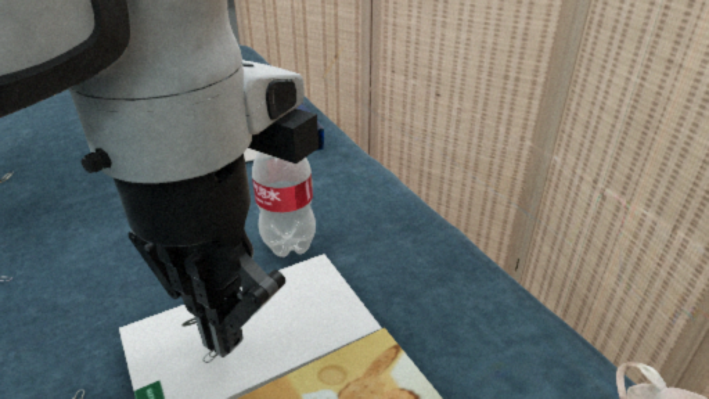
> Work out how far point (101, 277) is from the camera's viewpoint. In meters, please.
It's roughly 0.513 metres from the lens.
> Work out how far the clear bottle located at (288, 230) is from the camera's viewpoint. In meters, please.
It's roughly 0.507 metres from the lens.
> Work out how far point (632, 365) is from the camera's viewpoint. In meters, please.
It's roughly 0.311 metres from the lens.
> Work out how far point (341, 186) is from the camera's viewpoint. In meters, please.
It's roughly 0.656 metres from the lens.
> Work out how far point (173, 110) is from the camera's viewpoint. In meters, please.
It's roughly 0.238 metres from the lens.
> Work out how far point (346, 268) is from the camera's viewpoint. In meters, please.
It's roughly 0.524 metres from the lens.
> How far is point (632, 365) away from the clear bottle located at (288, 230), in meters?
I get 0.317 metres.
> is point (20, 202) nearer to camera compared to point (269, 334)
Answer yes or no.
no
